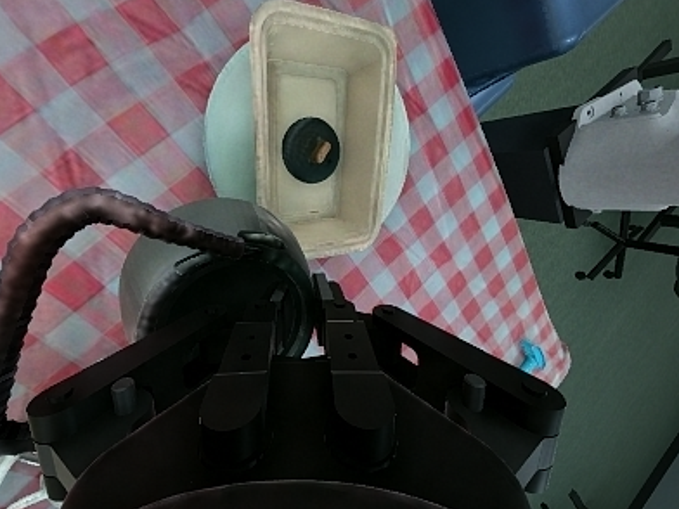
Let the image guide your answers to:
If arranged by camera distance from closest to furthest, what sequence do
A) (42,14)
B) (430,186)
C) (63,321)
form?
(42,14) → (63,321) → (430,186)

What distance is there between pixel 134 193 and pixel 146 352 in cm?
19.2

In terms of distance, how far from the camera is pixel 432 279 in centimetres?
40.4

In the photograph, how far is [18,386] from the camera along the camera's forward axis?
0.214 m

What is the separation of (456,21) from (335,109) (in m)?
0.341

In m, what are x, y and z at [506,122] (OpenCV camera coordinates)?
(0.324, -0.267, 0.584)

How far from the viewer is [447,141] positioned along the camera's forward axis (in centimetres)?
35.5

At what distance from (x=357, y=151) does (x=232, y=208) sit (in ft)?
0.540

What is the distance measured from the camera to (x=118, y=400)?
68mm

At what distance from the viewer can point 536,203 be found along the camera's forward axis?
52.1 cm

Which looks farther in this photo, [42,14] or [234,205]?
[42,14]

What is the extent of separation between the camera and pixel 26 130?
17.4 cm

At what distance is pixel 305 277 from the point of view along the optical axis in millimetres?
129

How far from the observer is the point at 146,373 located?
0.258 ft

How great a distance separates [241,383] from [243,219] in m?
0.083

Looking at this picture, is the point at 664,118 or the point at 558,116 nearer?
the point at 664,118

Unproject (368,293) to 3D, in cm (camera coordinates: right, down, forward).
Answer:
(3.1, 4.5, 35.8)

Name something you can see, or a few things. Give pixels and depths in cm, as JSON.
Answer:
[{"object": "dark grey teapot", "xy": [229, 260], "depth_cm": 11.3}, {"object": "beige rectangular food box", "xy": [361, 77], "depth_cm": 24.7}]
